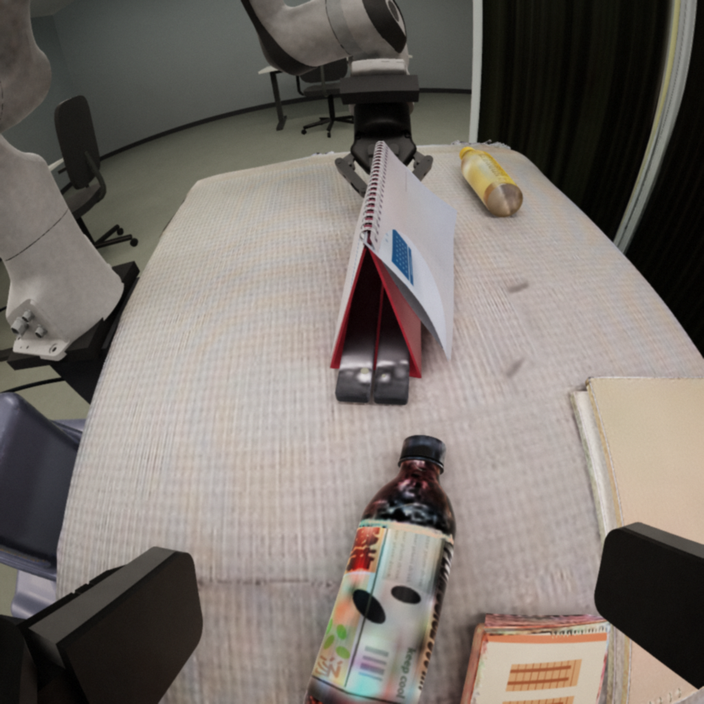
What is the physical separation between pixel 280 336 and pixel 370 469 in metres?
0.162

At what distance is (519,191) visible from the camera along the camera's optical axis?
421mm

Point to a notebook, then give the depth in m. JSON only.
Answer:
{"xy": [586, 425], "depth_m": 0.243}

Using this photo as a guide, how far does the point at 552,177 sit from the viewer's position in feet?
2.730

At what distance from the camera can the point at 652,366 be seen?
10.93 inches

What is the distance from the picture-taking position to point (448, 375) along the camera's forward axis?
0.299 meters

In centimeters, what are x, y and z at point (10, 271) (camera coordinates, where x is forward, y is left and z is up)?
(27.4, 40.9, 9.7)

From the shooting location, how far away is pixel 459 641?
0.167m

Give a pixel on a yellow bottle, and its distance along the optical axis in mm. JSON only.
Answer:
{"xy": [491, 194], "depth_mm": 429}

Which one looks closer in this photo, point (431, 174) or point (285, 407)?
point (285, 407)

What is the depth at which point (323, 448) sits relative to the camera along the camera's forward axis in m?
0.267

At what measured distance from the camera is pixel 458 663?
15.7 cm

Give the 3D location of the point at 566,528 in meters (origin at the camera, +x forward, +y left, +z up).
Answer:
(0.203, -0.158, -0.130)

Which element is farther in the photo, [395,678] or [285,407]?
[285,407]

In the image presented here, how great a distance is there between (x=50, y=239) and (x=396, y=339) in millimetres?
402

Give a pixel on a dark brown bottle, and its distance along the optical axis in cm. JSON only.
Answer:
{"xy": [372, 603], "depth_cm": 14.6}

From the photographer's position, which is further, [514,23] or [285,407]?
[514,23]

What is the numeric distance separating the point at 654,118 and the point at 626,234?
0.336 m

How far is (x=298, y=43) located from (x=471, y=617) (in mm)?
583

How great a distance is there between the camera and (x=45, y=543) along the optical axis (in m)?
0.293
